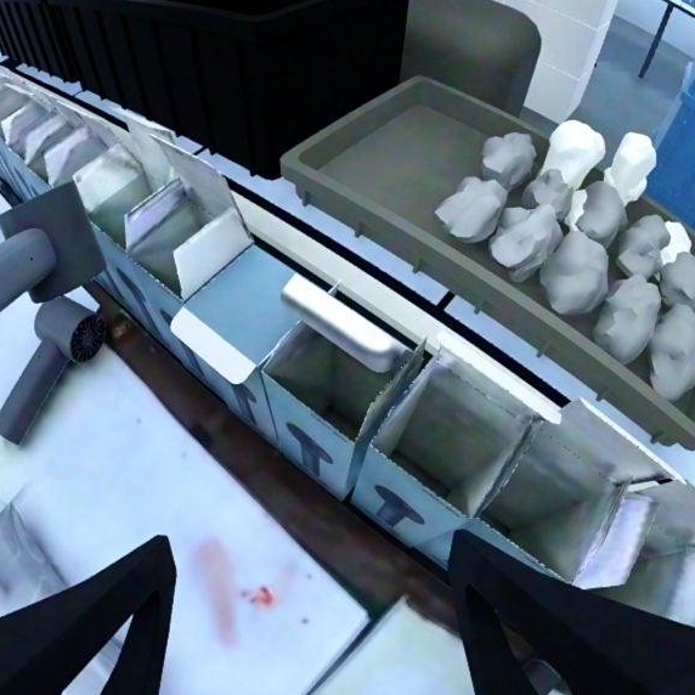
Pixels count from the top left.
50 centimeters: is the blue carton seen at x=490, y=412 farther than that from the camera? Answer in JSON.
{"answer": false}

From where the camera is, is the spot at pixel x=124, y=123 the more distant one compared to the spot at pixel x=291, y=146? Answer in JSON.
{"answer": true}

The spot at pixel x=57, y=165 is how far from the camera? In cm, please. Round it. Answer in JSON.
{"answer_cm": 33}

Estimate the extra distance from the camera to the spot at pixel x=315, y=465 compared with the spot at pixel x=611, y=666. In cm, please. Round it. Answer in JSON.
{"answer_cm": 31}

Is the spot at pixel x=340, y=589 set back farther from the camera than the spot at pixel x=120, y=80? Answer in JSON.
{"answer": false}

